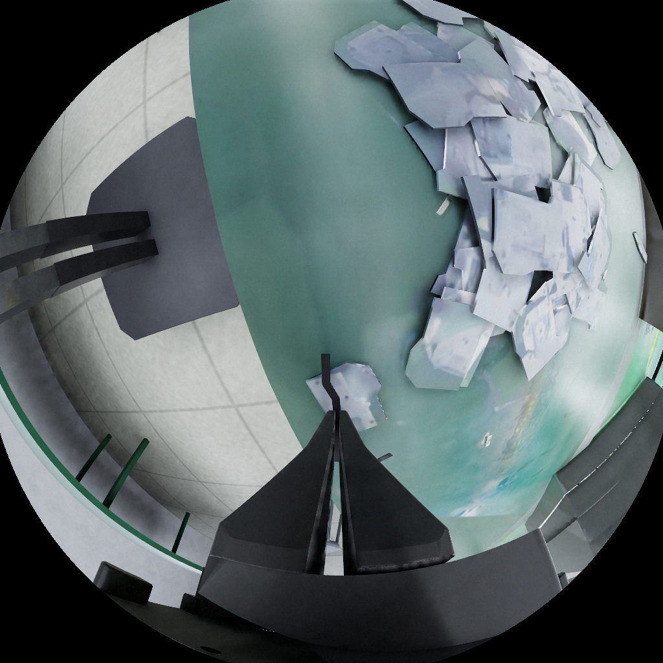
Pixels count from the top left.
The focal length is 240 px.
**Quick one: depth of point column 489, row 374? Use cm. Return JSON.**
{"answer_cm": 12.4}

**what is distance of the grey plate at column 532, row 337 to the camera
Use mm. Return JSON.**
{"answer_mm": 99}

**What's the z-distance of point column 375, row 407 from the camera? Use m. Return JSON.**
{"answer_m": 0.130}

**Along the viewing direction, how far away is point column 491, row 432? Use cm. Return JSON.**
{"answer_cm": 14.8}

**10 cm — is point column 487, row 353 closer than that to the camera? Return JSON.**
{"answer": false}

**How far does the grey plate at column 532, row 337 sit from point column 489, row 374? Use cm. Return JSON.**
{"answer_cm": 3.7}

